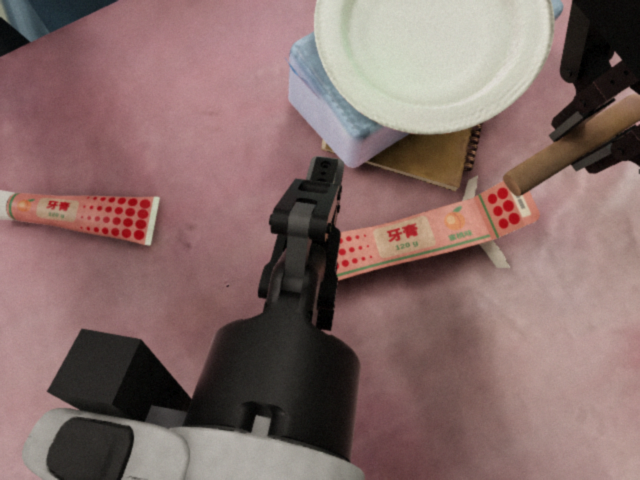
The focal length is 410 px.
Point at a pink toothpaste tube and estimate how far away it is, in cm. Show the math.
Position in the image: (105, 216)
Edge pixels: (10, 216), (154, 221)
Span in the image = sqrt((154 - 10)**2 + (221 - 216)**2) = 144 px
Physical span ~ 14.1 cm
Distance = focal length * physical span / span in the image = 410 * 14.1 / 144 = 40.1 cm
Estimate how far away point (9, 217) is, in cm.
41.2
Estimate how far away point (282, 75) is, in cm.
44.4
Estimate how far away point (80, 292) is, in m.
0.418
